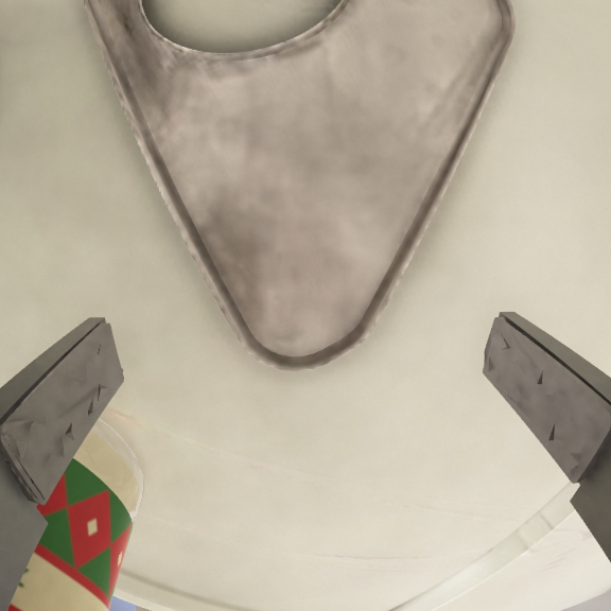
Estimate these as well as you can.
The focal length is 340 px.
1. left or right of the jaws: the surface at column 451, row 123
right
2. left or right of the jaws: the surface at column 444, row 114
right
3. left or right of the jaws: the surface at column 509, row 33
right
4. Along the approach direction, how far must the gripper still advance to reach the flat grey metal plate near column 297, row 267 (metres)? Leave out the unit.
0.043
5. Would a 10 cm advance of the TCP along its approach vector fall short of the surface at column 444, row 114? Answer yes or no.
no
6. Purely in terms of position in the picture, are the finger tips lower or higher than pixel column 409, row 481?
higher
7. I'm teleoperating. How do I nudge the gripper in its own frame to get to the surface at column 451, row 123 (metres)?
0.049 right / 0.056 up / 0.045 forward
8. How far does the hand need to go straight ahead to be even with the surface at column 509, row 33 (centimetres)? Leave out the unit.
4.3
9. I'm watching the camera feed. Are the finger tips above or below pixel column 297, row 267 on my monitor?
below
